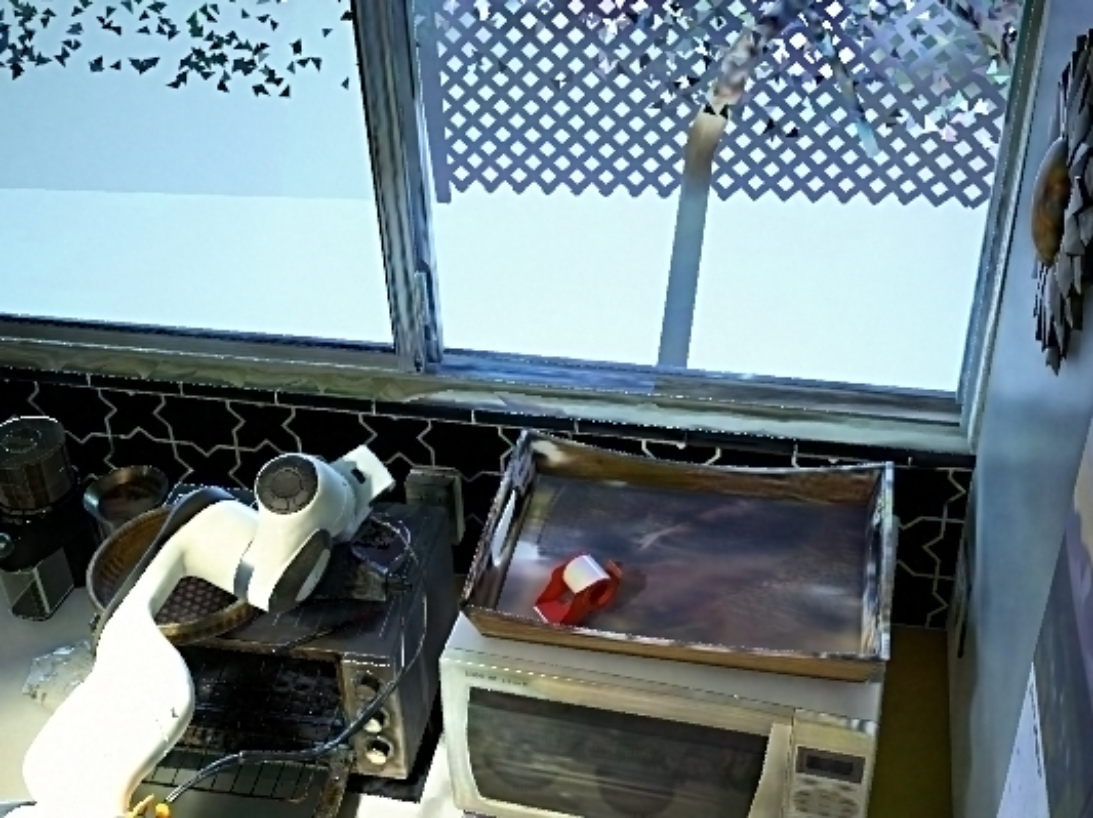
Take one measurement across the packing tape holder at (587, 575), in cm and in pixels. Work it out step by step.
Actual size ≈ 11.2 cm
Edges: (540, 614), (614, 563)
Apparent size = √((614 − 540)² + (614 − 563)²) = 90 px
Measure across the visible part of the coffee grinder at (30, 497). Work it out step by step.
Actual size ≈ 31.0 cm
Edges: (10, 420), (59, 608)
Apparent size = √((59 − 10)² + (608 − 420)²) = 194 px
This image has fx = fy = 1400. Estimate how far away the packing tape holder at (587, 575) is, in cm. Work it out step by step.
Distance = focal length × actual size ÷ apparent size = 1400 × 11.2 ÷ 90 = 174.2 cm
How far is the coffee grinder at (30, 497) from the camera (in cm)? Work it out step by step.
Distance = focal length × actual size ÷ apparent size = 1400 × 31.0 ÷ 194 = 223.7 cm
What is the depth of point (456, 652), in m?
1.697
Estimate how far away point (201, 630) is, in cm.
175.8
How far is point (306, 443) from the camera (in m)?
2.164
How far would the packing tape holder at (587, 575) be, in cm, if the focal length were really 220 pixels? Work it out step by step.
Distance = focal length × actual size ÷ apparent size = 220 × 11.2 ÷ 90 = 27.4 cm
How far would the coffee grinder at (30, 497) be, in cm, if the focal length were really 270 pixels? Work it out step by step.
Distance = focal length × actual size ÷ apparent size = 270 × 31.0 ÷ 194 = 43.1 cm
